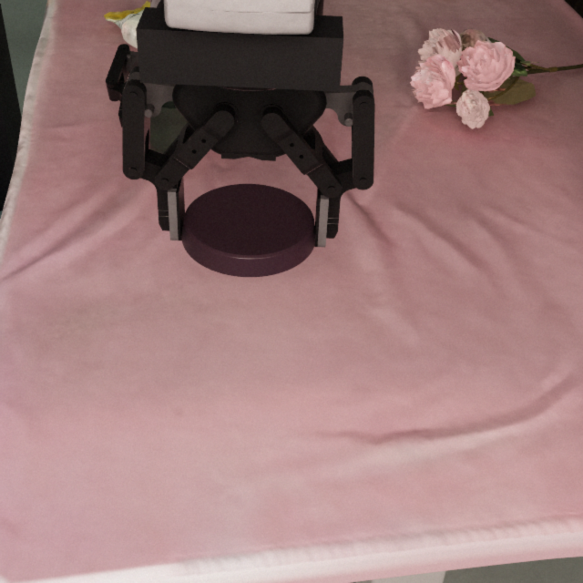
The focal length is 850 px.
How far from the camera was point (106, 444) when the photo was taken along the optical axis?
0.57m

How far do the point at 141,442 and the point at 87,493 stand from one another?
0.168 ft

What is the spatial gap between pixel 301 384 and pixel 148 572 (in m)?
0.18

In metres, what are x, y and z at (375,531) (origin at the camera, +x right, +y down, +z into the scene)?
(0.052, 0.148, 0.525)

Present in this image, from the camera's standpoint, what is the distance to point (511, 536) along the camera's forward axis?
532 millimetres

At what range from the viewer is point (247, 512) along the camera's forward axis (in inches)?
21.02

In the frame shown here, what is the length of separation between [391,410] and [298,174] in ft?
1.06

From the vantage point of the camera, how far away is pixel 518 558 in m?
0.55

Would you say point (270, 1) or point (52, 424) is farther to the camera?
point (52, 424)

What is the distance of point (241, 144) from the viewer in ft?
1.57

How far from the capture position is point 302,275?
0.72 meters

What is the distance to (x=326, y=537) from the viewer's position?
0.52 metres

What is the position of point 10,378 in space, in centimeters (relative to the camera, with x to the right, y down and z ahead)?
(-20.4, 6.3, 61.7)

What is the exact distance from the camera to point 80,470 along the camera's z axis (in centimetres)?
55.5

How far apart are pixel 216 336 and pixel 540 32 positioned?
74.2cm

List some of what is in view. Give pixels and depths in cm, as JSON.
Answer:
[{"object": "pink artificial flower bouquet", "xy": [442, 63], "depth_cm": 90.5}]

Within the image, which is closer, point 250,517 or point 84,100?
point 250,517

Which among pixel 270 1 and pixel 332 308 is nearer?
pixel 270 1
